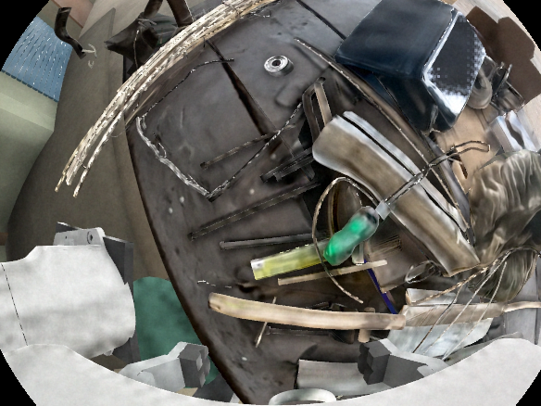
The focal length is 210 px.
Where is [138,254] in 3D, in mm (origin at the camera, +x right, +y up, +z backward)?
(-764, -289, -1042)

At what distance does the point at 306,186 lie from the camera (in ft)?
0.608

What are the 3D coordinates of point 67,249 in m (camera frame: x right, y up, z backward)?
(-0.217, -0.047, -0.149)

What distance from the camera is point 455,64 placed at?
136mm

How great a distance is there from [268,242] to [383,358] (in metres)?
0.131

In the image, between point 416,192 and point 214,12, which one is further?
point 214,12

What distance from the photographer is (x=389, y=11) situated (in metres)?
0.166

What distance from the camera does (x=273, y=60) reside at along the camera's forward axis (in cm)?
20.7

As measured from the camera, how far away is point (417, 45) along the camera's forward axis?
0.462ft

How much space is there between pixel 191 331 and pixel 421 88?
25.68 inches

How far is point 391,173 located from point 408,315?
0.432 feet

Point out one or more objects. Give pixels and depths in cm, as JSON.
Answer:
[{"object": "white box", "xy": [503, 131], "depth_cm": 13.8}, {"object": "curved brownish strip", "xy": [347, 143], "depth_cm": 15.9}, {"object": "dark blue case", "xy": [415, 21], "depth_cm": 14.6}, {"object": "long wooden rod", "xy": [276, 317], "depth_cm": 14.8}, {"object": "olive rag", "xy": [499, 226], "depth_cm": 13.2}]

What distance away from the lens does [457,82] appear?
0.145 metres

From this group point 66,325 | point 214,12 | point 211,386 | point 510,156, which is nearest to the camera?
point 66,325

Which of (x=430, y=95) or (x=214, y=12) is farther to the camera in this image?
(x=214, y=12)

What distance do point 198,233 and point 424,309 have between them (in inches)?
9.08

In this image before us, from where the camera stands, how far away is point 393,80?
0.178m

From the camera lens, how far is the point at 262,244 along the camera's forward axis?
18.4cm
